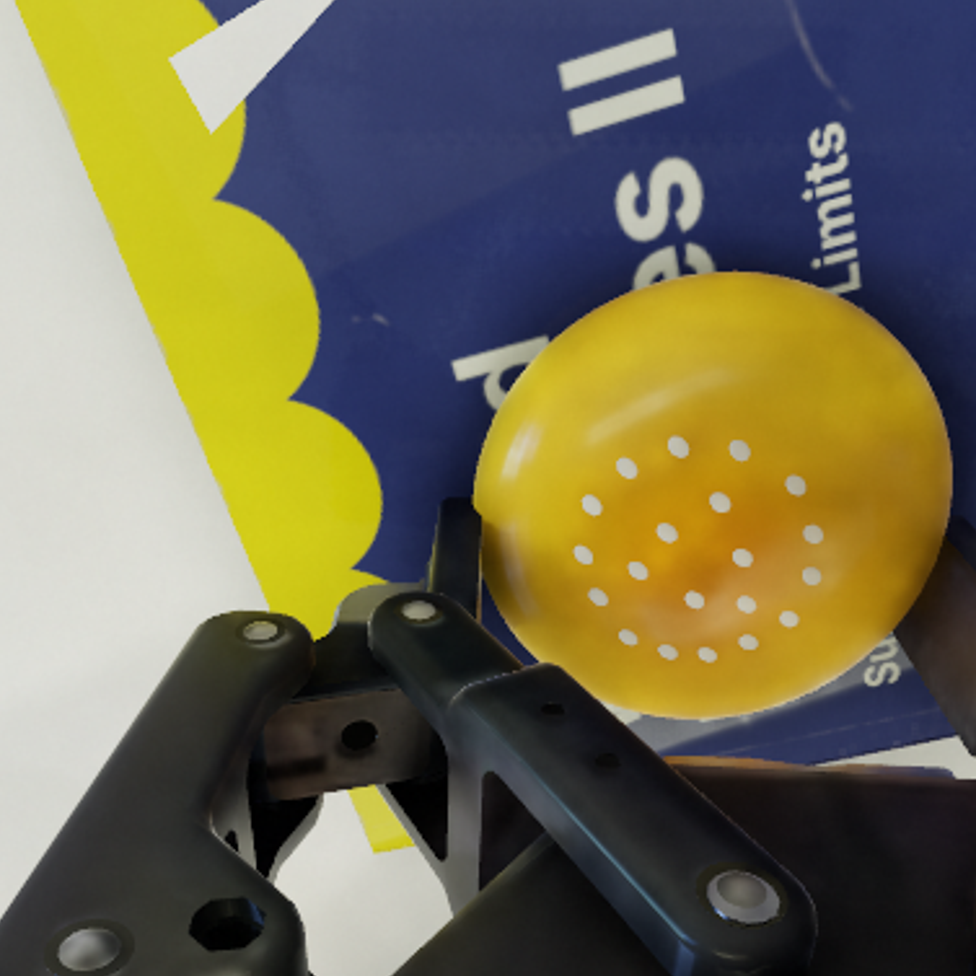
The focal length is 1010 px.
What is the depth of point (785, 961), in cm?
7.3
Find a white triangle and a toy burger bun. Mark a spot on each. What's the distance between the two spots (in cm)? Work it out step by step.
White triangle: at (288, 14), depth ≈ 13.3 cm
Toy burger bun: at (809, 475), depth ≈ 13.7 cm
Offset in the image plane ≈ 9.2 cm
Depth offset = 13.7 - 13.3 = 0.4 cm
Distance = √(offset in the image plane² + depth offset²) = √(9.2² + 0.4²) = 9.2 cm
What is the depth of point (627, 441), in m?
0.138
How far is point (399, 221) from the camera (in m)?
0.145
